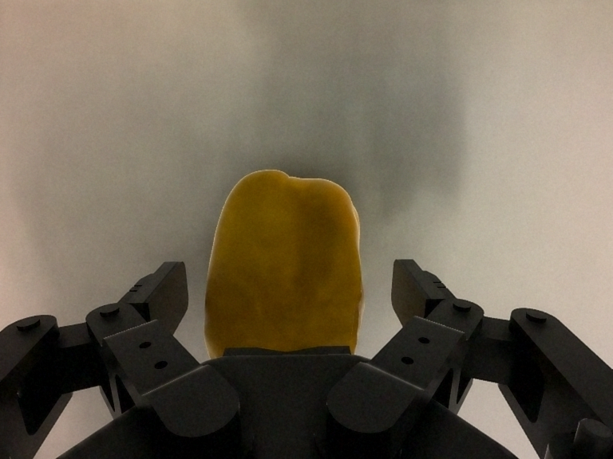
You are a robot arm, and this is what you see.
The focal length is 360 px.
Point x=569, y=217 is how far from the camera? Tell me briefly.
19.3 centimeters.
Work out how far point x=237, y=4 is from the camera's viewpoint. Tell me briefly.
16.0 centimeters from the camera.
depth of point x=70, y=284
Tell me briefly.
Close to 19.7 centimeters.
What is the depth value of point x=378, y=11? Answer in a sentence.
It's roughly 16.2 centimeters from the lens.
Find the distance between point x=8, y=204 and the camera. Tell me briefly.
18.3 centimeters.
